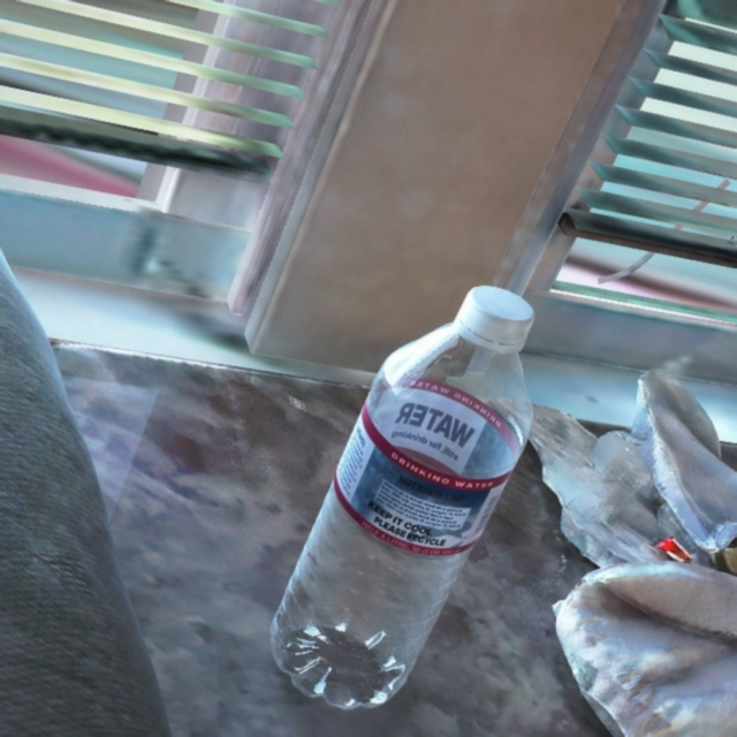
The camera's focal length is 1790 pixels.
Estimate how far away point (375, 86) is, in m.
0.955
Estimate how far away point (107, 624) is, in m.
0.561
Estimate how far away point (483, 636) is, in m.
0.834
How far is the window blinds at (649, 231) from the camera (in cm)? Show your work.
Real size: about 2.9 cm
Edges: (646, 250), (655, 202)
Size in the image = sqrt((655 - 646)^2 + (250 - 202)^2) = 49 px
Distance = focal length * real size / size in the image = 1790 * 2.9 / 49 = 105.9 cm
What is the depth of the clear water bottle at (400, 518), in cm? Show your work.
Real size: about 6.2 cm
Edges: (330, 486), (470, 551)
Size in the image = sqrt((470 - 330)^2 + (551 - 486)^2) = 154 px
Distance = focal length * real size / size in the image = 1790 * 6.2 / 154 = 72.1 cm
